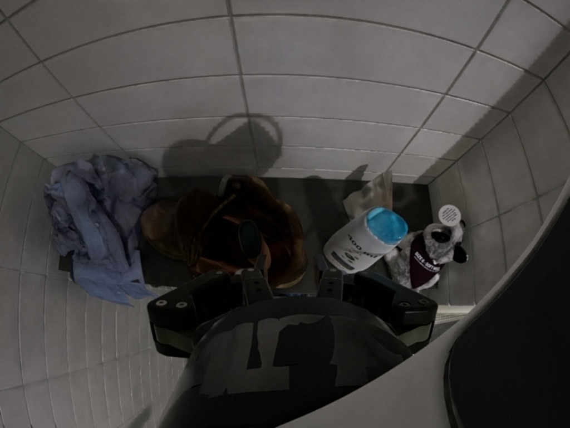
Between the white bottle at <350, 242> and the blue cloth at <102, 214>, how much farther out is the latter? Tell me briefly. -> It's 2.4 inches deeper.
How far does the point at <540, 92> lie from the point of view of this shot? Tell me briefly. -> 7.4 inches.
Which one is closer to the lens, the point at <87, 237> or the point at <345, 5>, in this image? Tell me briefly. -> That would be the point at <345, 5>.
The point at <50, 127> — depth? Tell me briefly. -> Approximately 11.7 inches.
Judging from the image, how far is the white bottle at <350, 242> from the blue cloth at <102, 214>? Tell me briefly. -> Just about 14.9 inches.
Compute the norm of the vector from the point at <164, 250> to the point at <540, 92>. Tell me briefly. -> Estimated: 23.4 inches.
